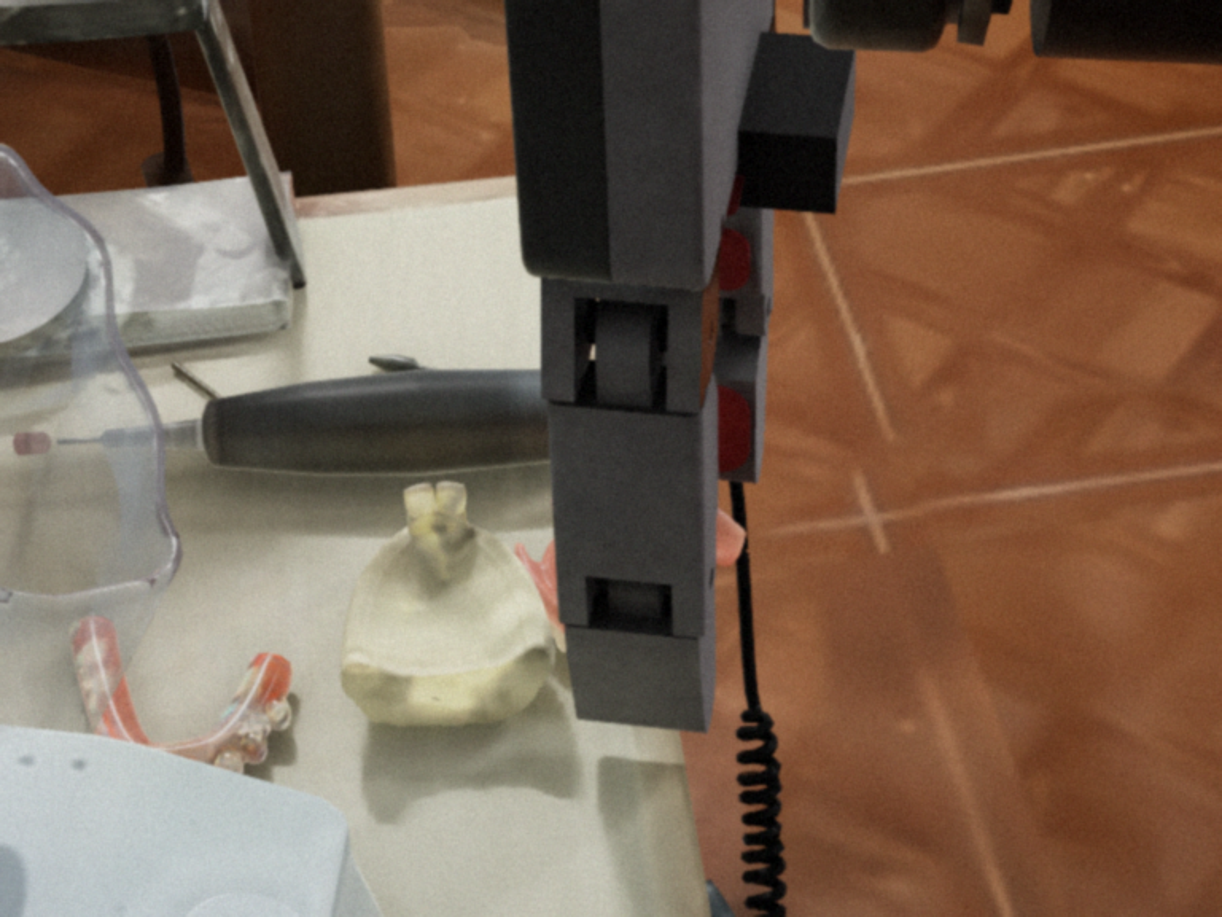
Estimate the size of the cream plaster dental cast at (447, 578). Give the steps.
True size ~ 6.6 cm
Endpoints: (447, 482), (447, 725)
Size in pixels = 725 - 482 = 243 px
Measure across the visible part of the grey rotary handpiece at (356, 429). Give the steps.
True size ~ 2.8 cm
Endpoints: (351, 377), (361, 475)
Size in pixels = sqrt((361 - 351)**2 + (475 - 377)**2) = 99 px
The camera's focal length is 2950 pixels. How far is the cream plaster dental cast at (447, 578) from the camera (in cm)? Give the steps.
Depth = focal length * true size / size in pixels = 2950 * 6.6 / 243 = 80.1 cm
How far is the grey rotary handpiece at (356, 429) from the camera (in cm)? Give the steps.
Depth = focal length * true size / size in pixels = 2950 * 2.8 / 99 = 83.4 cm
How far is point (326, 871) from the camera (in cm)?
67.9
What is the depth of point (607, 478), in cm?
69.6
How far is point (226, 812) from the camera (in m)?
0.678
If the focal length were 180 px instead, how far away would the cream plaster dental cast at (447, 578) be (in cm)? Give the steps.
Depth = focal length * true size / size in pixels = 180 * 6.6 / 243 = 4.9 cm
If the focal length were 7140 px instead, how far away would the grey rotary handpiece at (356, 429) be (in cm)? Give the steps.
Depth = focal length * true size / size in pixels = 7140 * 2.8 / 99 = 201.9 cm
